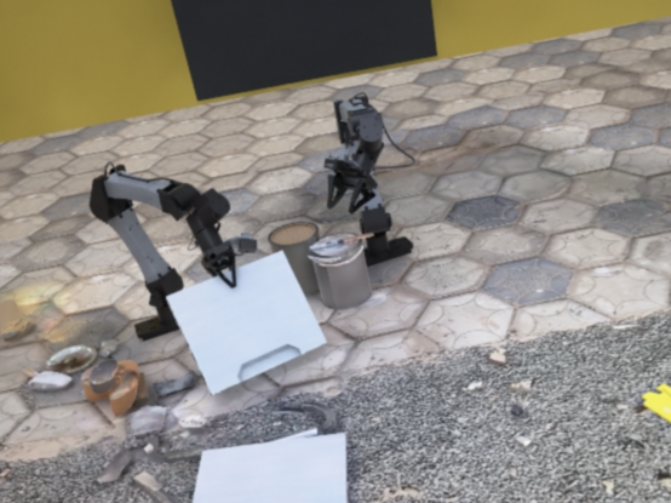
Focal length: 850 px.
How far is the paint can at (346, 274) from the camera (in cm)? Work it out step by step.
True size ≈ 13.4 cm
Endpoints: (317, 281), (366, 270)
Size in pixels = √((366 − 317)² + (281 − 270)²) = 50 px
Depth = focal length × true size / size in pixels = 850 × 13.4 / 50 = 227.8 cm
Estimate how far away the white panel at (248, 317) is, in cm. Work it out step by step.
True size ≈ 31.0 cm
Endpoints: (187, 346), (303, 293)
Size in pixels = √((303 − 187)² + (346 − 293)²) = 128 px
Depth = focal length × true size / size in pixels = 850 × 31.0 / 128 = 205.9 cm
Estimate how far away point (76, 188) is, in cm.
346.0
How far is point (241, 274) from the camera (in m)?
2.061
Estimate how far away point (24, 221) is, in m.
3.243
